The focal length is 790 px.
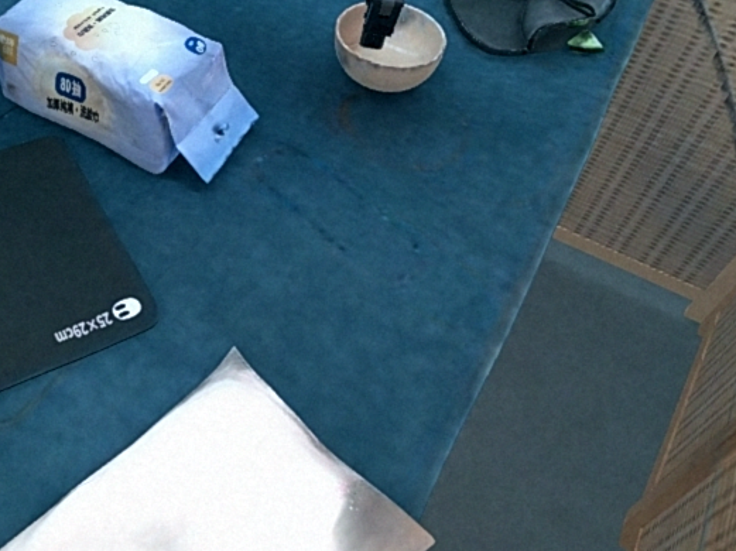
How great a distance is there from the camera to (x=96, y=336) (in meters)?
0.61

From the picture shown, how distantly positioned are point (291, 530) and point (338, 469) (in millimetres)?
64

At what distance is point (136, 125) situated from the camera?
0.68 metres

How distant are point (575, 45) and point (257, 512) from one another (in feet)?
2.26

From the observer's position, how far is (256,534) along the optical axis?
504 mm

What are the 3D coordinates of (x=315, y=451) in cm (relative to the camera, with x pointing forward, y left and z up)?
(57.0, 3.9, -12.1)

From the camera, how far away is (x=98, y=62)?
0.66m

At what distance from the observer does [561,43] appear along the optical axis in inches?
38.08

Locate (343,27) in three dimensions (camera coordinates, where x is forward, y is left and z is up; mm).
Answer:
(857, 26, 275)

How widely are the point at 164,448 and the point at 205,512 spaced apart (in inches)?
2.10

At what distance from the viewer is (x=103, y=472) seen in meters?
0.53

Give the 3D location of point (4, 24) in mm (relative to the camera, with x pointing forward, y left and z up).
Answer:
(677, 340, 235)

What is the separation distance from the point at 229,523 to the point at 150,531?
1.95 inches

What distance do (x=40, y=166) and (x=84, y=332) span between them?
19.4 centimetres

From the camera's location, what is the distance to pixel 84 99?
694 millimetres

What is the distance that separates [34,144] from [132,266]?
0.18 m

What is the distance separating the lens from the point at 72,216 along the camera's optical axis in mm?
679

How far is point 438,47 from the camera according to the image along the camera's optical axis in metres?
0.86
